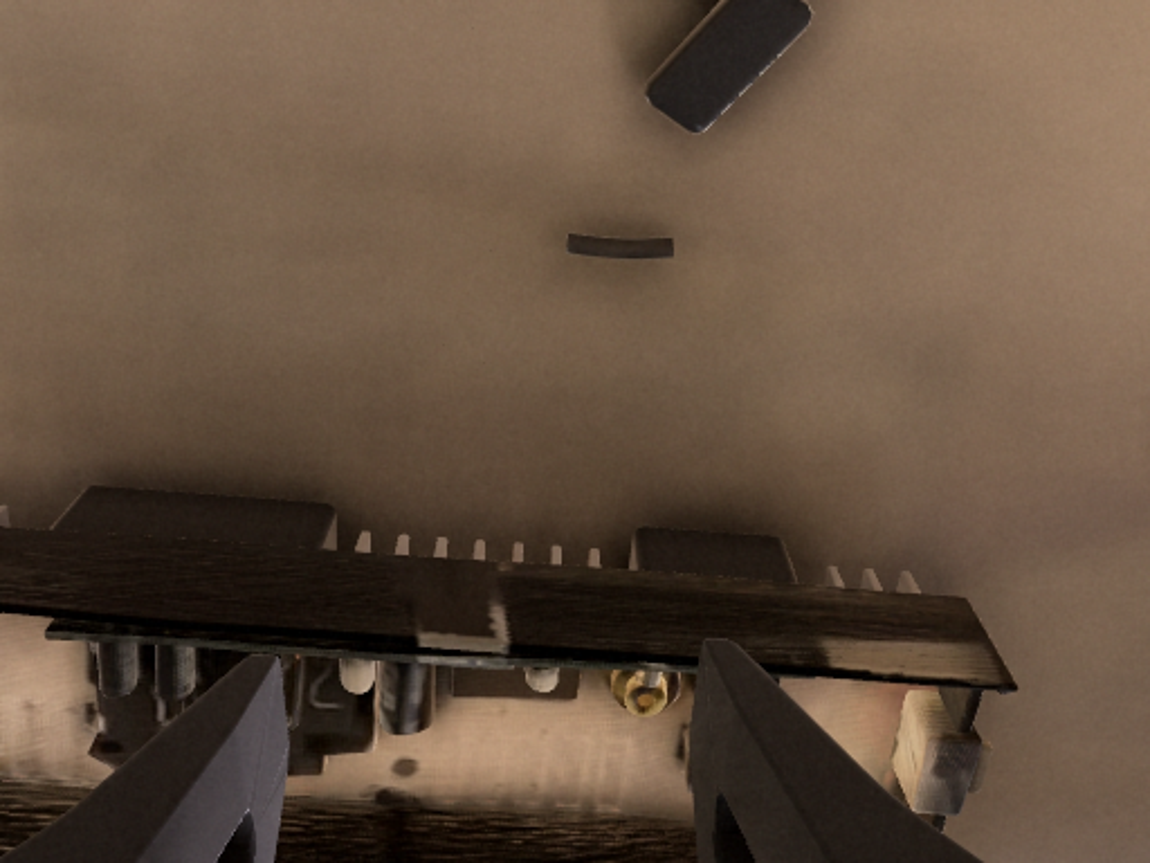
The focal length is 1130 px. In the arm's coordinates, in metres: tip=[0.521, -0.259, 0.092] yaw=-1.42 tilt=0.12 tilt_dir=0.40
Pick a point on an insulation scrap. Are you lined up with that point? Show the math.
Insulation scrap: pixel (654, 250)
Where the gripper would land: (519, 405)
Offset right in the image: about 0.019 m
Offset up in the image: about 0.027 m
Image right, in the arm's axes = (cos(yaw), sin(yaw)) = (cos(-1.42), sin(-1.42)) = (0.150, -0.989)
Image up, in the arm's axes = (-sin(yaw), cos(yaw)) = (0.989, 0.150)
Move = offset right * image right + offset up * image up = 0.019 * (0.150, -0.989) + 0.027 * (0.989, 0.150) = (0.030, -0.015) m
New position = tip + move = (0.521, -0.259) + (0.030, -0.015) = (0.551, -0.274) m
Distance to move = sqrt(0.030^2 + (-0.015)^2) = 0.034 m
Lined up (within 0.02 m)? 0.034 >= 0.02, so no
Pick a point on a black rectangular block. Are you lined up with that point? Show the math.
Black rectangular block: pixel (726, 61)
Where the gripper would land: (519, 405)
Offset right in the image: about 0.027 m
Offset up in the image: about 0.056 m
Image right, in the arm's axes = (cos(yaw), sin(yaw)) = (cos(-1.42), sin(-1.42)) = (0.150, -0.989)
Image up, in the arm's axes = (-sin(yaw), cos(yaw)) = (0.989, 0.150)
Move = offset right * image right + offset up * image up = 0.027 * (0.150, -0.989) + 0.056 * (0.989, 0.150) = (0.059, -0.018) m
New position = tip + move = (0.521, -0.259) + (0.059, -0.018) = (0.580, -0.277) m
Distance to move = sqrt(0.059^2 + (-0.018)^2) = 0.062 m
Lined up (within 0.02 m)? 0.062 >= 0.02, so no
